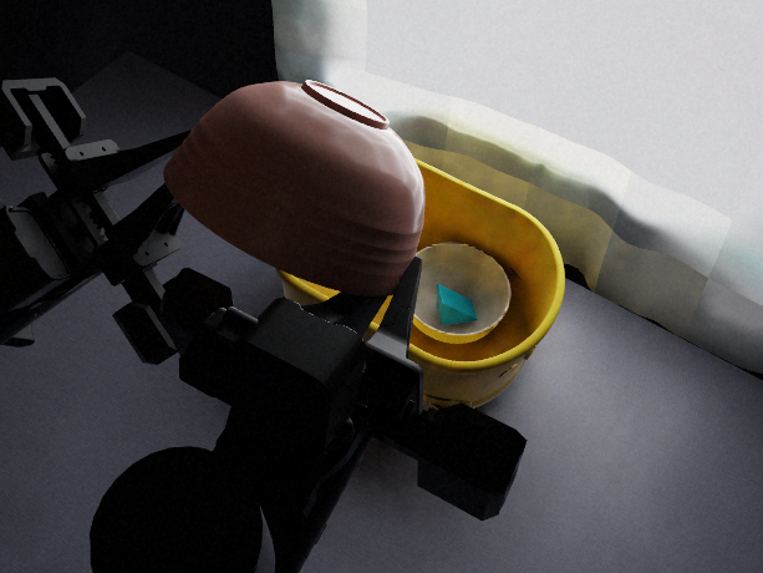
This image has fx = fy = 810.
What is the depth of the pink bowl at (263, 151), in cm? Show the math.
Real size ≈ 13.0 cm
Edge pixels: (196, 123), (420, 235)
Apparent size = √((420 − 196)² + (235 − 123)²) = 250 px
Distance from the camera = focal length × real size ÷ apparent size = 810 × 13.0 ÷ 250 = 42.1 cm
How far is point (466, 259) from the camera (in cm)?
92.1
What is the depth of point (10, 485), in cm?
79.9
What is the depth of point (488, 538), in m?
0.767
